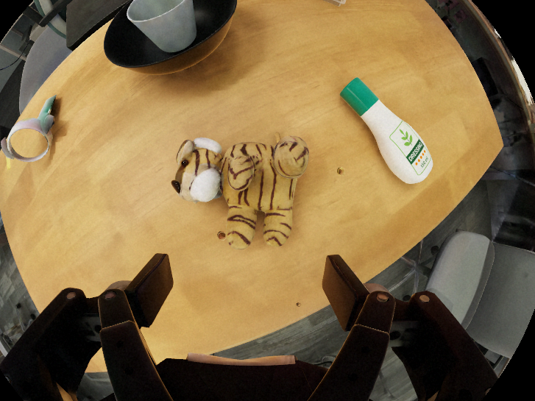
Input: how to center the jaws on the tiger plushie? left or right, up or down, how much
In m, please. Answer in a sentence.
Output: In its own frame, the gripper should go toward the tiger plushie by 0.001 m to the left and 0.040 m up.
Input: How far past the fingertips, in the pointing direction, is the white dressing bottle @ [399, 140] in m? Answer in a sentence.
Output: Projected onto the approach axis, the distance from the fingertips to the white dressing bottle @ [399, 140] comes to 0.092 m.
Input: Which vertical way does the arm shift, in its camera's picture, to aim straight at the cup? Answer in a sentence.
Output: In my own camera frame, to point at the cup I have to go up.
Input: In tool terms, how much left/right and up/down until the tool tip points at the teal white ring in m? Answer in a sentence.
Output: Relative to where the gripper currently aims, the teal white ring lies 0.324 m to the left and 0.146 m up.
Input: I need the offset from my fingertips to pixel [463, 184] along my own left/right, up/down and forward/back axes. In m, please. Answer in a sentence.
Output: For the jaws to reach pixel [463, 184], they need to travel 0.375 m to the right, 0.041 m up and 0.124 m forward.
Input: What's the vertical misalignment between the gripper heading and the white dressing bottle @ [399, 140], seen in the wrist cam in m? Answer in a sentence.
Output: In gripper coordinates, the vertical delta from the gripper's pointing axis to the white dressing bottle @ [399, 140] is 0.086 m up.
